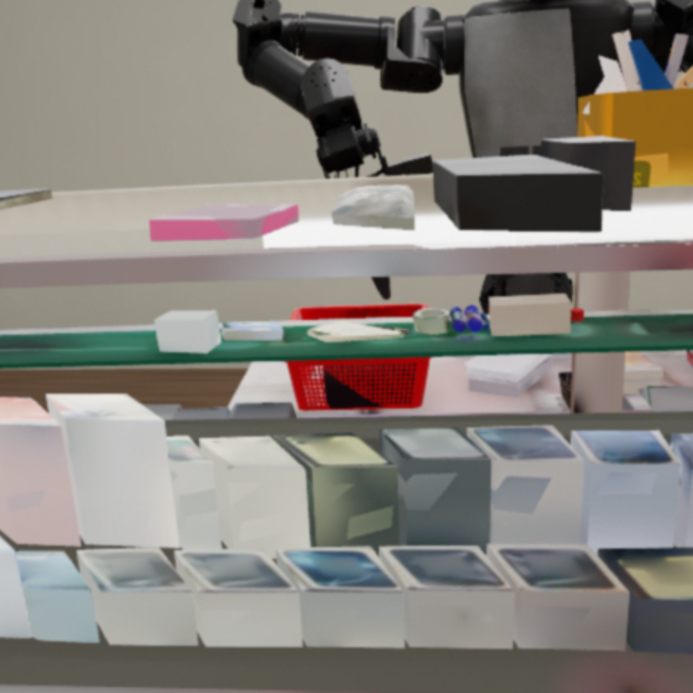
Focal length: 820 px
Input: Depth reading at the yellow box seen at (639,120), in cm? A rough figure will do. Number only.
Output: 80
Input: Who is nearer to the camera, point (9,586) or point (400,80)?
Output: point (9,586)
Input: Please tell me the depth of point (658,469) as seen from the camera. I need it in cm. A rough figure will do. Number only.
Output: 81
